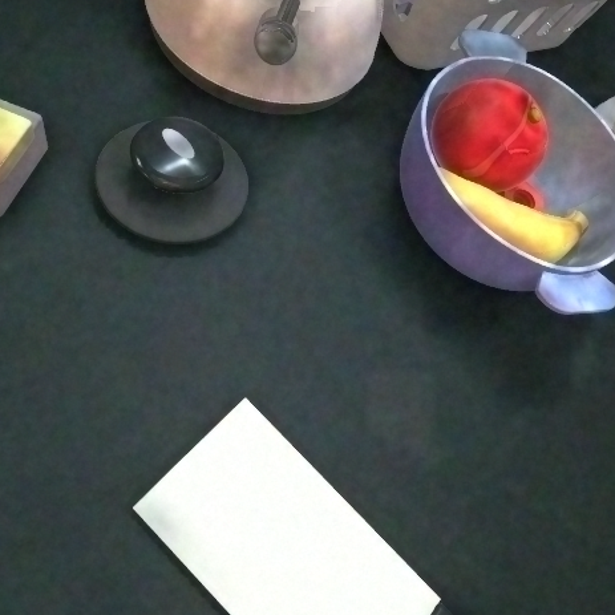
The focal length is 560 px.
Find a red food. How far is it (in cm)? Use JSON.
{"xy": [497, 136], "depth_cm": 25.6}
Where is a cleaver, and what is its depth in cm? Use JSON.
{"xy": [253, 547], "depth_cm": 18.9}
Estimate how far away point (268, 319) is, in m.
0.236
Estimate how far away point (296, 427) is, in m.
0.220
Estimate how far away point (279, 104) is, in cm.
27.8
